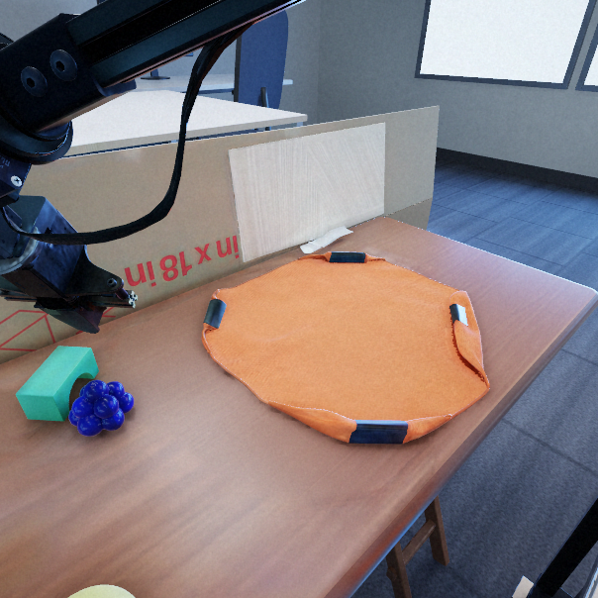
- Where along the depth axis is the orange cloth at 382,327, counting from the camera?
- 0.438 meters
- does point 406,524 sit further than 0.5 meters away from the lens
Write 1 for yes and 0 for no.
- 0
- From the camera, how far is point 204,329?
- 0.419 meters
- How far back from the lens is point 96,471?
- 0.289 meters
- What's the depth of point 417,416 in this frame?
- 0.334 meters
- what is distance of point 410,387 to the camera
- 0.360 meters
